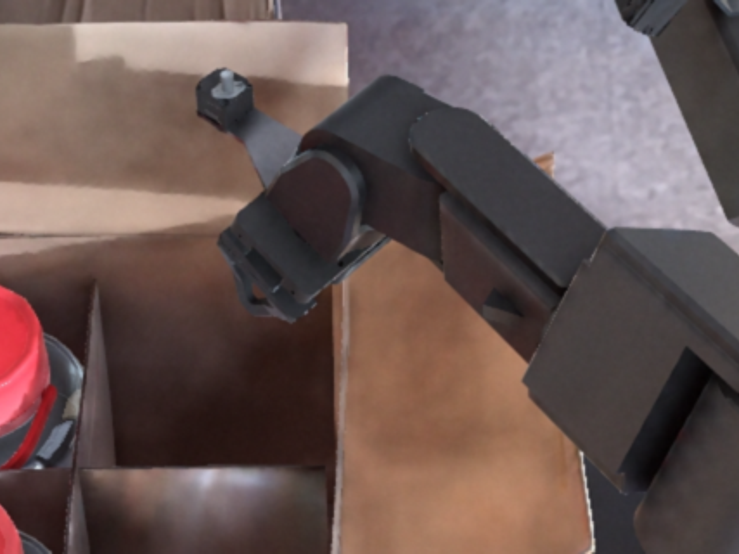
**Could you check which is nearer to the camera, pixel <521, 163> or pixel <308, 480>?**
Pixel <521, 163>.

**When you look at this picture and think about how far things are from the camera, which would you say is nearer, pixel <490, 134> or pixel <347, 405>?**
Pixel <490, 134>.

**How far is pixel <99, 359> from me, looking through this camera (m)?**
Approximately 1.49 meters.

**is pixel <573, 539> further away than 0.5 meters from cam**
Yes.

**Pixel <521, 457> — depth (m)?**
Approximately 1.23 meters.

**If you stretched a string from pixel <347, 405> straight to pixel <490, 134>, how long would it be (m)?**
Approximately 0.31 meters.

